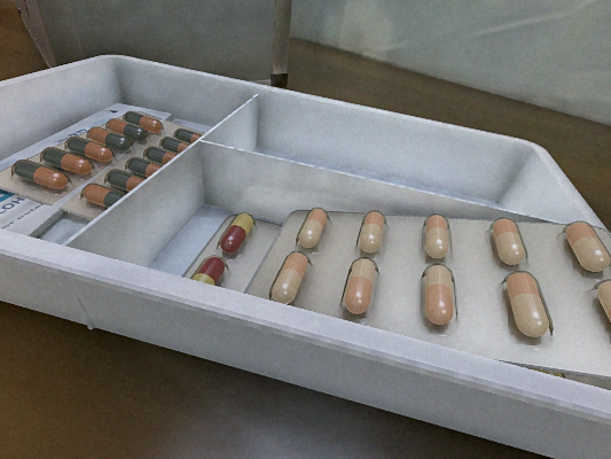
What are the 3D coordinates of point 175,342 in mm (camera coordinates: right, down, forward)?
(-35, 31, 95)

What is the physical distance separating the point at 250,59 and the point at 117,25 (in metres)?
0.090

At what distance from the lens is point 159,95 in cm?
19.9

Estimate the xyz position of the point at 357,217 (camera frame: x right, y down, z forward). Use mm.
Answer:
(20, -5, 130)

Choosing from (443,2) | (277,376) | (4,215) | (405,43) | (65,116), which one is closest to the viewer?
(277,376)

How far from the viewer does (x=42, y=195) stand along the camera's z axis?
0.126 meters

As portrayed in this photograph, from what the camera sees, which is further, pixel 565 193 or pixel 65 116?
pixel 65 116

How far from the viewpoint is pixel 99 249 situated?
0.312 ft

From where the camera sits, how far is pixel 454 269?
0.333 feet

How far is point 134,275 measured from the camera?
0.074m

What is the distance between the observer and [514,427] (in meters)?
0.080

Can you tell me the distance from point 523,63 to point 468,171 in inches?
10.61

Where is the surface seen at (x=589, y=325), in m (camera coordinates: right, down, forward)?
(0.069, 0.023, 0.080)

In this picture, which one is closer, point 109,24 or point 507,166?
point 507,166

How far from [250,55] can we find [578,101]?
13.22 inches

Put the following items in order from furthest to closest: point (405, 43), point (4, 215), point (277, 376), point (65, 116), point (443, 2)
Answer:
point (405, 43) > point (443, 2) > point (65, 116) > point (4, 215) > point (277, 376)

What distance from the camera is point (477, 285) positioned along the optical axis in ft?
0.312

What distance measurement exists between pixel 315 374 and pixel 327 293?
23 millimetres

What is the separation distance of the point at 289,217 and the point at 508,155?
119mm

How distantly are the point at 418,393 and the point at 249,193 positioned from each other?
0.096m

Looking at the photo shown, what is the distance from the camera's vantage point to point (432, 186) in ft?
0.614

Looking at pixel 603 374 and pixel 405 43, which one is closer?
pixel 603 374

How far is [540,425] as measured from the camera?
3.01 inches
